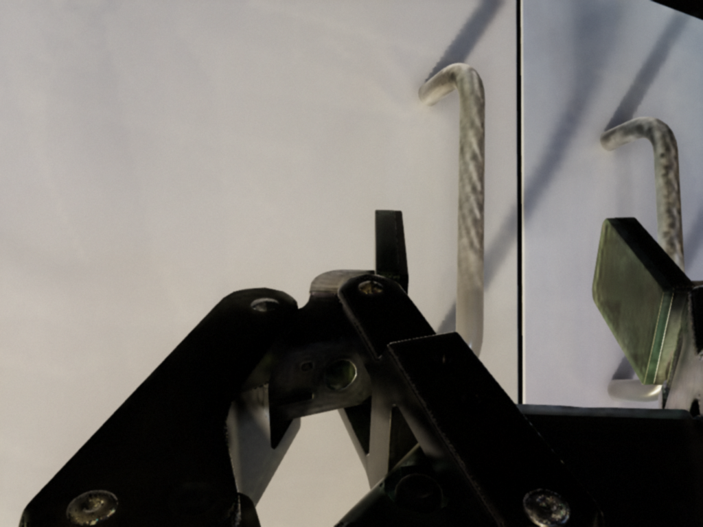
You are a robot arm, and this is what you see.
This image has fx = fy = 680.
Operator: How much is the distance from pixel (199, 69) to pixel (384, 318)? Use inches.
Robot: 5.2 in
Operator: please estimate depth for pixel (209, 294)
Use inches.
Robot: 7.9 in
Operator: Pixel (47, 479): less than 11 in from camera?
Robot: yep
